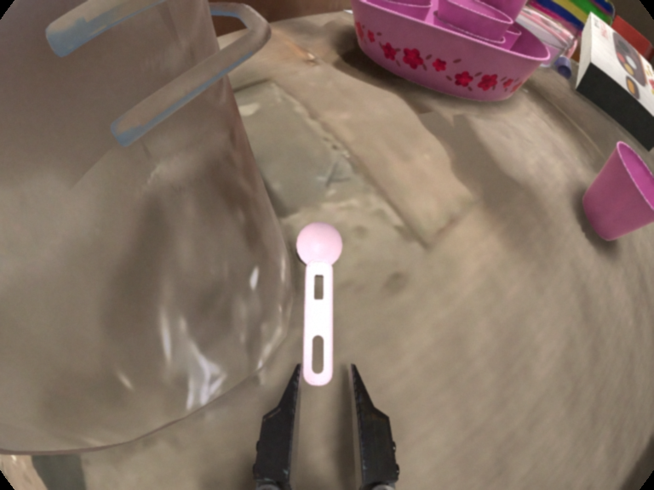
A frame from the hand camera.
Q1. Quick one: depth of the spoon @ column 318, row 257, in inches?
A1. around 6.2 in

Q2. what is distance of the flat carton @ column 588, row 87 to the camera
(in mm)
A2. around 267 mm

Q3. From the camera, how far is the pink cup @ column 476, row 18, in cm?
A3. around 15.6 cm

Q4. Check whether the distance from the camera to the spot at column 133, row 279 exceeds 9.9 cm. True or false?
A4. false

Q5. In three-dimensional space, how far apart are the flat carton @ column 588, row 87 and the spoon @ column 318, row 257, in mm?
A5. around 566 mm

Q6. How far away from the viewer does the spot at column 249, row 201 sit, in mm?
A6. around 87 mm

